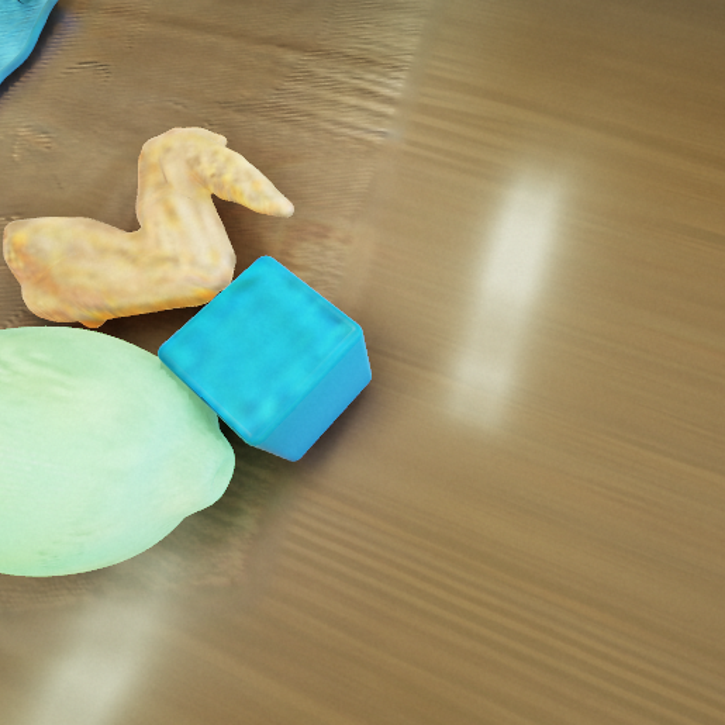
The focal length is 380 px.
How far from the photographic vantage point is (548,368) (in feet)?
0.317

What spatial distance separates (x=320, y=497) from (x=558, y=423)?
2.45 inches

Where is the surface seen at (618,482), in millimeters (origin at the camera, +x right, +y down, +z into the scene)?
(62, 29, 85)

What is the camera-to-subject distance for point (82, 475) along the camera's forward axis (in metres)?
0.059

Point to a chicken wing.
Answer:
(71,259)

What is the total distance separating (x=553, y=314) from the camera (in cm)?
10.2

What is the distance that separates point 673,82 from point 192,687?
0.747 feet

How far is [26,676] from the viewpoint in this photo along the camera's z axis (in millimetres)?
84

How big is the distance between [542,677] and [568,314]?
86 millimetres

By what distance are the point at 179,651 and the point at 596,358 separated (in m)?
0.121

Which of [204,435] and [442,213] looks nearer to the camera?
[204,435]

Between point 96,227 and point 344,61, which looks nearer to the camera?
point 96,227

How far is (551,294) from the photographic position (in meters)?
0.104

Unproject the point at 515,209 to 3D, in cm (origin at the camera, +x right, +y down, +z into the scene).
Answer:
(4.9, -4.8, 11.6)

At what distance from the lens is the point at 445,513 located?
0.087m

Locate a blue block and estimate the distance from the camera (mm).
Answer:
[307,361], 71 mm

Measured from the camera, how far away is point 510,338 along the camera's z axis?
0.101 meters

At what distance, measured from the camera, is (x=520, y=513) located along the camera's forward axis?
0.085 metres

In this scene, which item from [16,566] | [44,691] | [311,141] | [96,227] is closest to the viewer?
[16,566]
